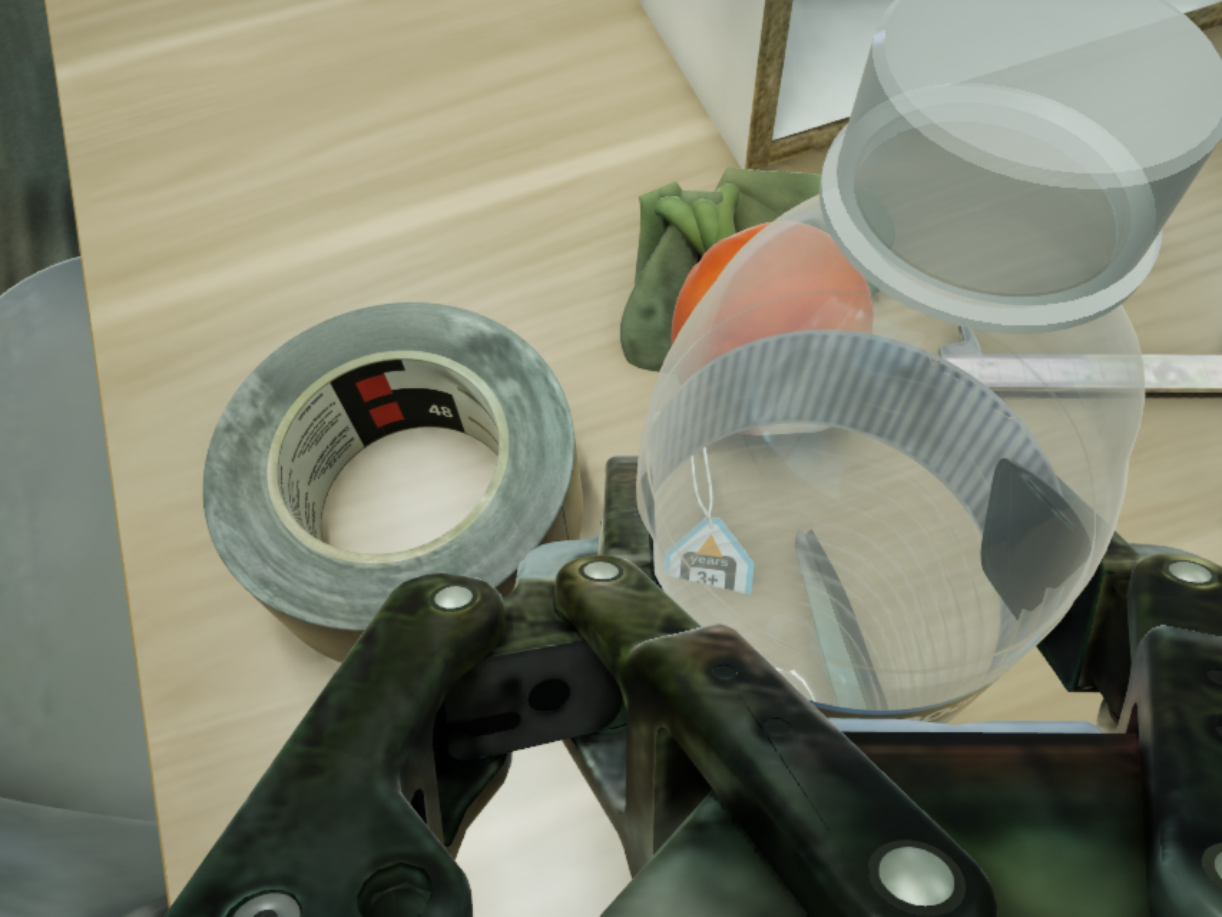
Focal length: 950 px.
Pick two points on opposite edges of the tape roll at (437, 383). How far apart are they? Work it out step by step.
Physical size ~ 12.7 cm
Edge pixels: (212, 540), (565, 397)
Apparent size = sqrt((565 - 212)**2 + (540 - 397)**2) = 381 px
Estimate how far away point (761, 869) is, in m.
0.080
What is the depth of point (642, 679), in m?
0.098
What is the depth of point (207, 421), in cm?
39.3
